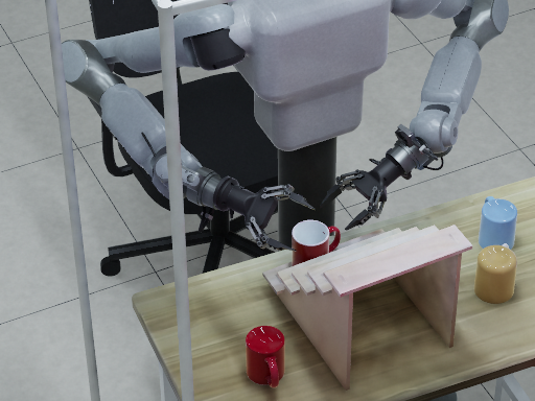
**is the tan mug at pixel (499,272) over 10 centimetres wide
(yes/no)**
No

**How long is the tan mug at pixel (499,272) in reality? Spell it out.**
Thirteen centimetres

**Could you tell me how far apart the tan mug at pixel (499,272) and the light blue mug at pixel (496,226) really are? Spell it out.**
Fifteen centimetres

